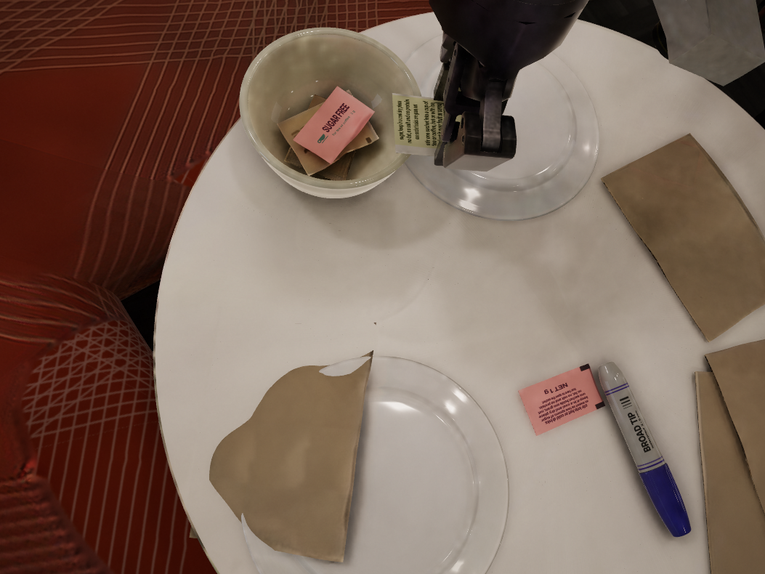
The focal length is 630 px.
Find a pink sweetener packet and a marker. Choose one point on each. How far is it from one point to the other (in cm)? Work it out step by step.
Pink sweetener packet: at (580, 386), depth ~ 49.7 cm
Marker: at (631, 429), depth ~ 48.1 cm
Difference across the image ~ 4.6 cm
Depth difference = 49.7 - 48.1 = 1.6 cm
Total distance = sqrt(difference across the image**2 + depth difference**2) = sqrt(4.6**2 + 1.6**2) = 4.9 cm
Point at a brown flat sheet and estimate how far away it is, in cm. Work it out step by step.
Location: (302, 431)
Opposite edges: (271, 547), (297, 367)
Span in the image = sqrt((297 - 271)**2 + (547 - 367)**2) = 182 px
Real span ~ 12.1 cm
Distance = focal length * real span / span in the image = 630 * 12.1 / 182 = 41.9 cm
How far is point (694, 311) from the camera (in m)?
0.535
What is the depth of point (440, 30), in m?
0.570
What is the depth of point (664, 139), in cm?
58.4
